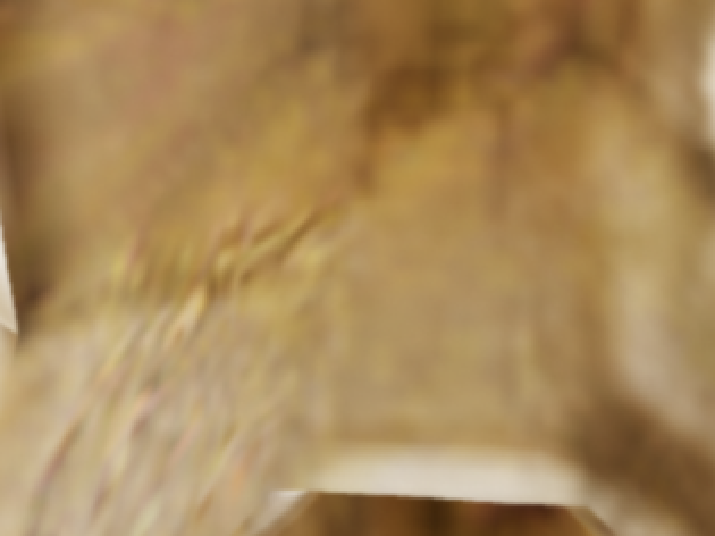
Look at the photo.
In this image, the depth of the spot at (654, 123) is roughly 3.6 inches.
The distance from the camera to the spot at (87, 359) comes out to 3.2 inches.
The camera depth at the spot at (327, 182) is 3.9 inches.
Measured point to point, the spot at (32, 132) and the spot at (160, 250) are 0.5 inches apart.
